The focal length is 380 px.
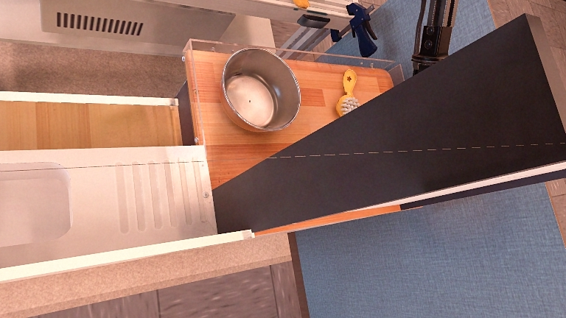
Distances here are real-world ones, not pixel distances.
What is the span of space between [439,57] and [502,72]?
253 mm

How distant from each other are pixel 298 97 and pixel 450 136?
0.36 metres

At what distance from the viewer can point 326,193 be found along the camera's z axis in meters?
0.27

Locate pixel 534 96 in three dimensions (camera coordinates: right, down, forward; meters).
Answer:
(0.099, -0.025, 0.150)

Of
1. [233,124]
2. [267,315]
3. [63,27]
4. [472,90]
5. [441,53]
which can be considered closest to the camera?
[472,90]

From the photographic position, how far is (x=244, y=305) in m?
0.99

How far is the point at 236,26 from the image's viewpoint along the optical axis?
970 mm

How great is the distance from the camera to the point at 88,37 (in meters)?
0.78

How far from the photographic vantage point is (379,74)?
27.54 inches

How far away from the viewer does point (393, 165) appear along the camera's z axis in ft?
0.70

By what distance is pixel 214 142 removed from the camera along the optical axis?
0.50 meters

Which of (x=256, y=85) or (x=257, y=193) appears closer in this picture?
(x=257, y=193)

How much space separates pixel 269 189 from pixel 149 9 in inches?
21.80

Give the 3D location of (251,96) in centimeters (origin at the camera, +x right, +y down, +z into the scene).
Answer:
(-4.5, -8.9, 54.5)

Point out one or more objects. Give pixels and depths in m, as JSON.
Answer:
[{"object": "metal bowl", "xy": [252, 94], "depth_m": 0.547}, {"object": "yellow brush", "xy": [346, 101], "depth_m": 0.600}]

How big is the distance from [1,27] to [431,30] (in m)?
0.75

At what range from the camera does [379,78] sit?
2.290 feet

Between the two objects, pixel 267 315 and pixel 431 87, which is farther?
pixel 267 315
